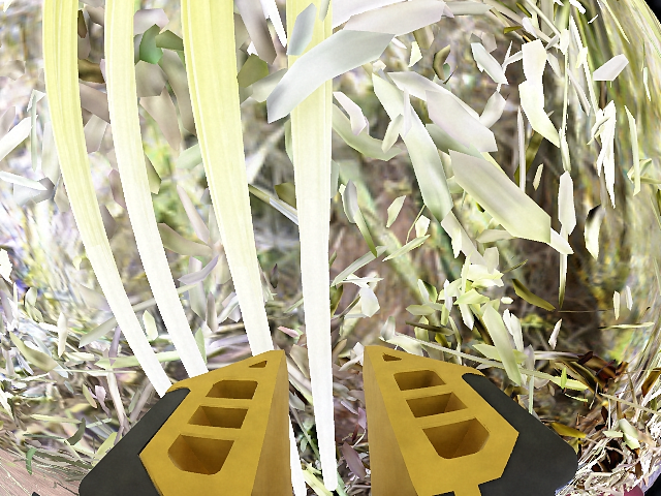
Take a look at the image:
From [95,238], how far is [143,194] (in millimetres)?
28

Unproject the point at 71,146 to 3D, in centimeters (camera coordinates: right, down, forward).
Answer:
(-7.9, -3.1, 6.4)

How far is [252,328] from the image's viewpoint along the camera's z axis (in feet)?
0.299

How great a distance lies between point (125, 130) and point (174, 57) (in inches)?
1.99

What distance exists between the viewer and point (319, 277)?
3.31 inches

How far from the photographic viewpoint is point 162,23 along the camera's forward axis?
0.210 feet

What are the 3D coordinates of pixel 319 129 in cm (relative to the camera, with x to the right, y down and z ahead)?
(-0.3, -2.8, 6.8)

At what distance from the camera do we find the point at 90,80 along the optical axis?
83 mm

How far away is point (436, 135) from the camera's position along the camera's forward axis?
0.097 metres

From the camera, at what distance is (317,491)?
0.710 ft

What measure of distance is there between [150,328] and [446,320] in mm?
185

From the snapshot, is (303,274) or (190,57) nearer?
(190,57)

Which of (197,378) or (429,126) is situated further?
(429,126)

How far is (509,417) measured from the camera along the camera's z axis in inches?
1.63

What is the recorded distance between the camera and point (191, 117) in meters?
0.107

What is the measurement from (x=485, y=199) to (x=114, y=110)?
110 mm

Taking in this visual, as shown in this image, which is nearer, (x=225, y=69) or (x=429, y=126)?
(x=225, y=69)

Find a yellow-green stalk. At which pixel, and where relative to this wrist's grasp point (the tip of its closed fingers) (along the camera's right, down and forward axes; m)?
[209, 100], offset (-0.028, -0.070, -0.027)
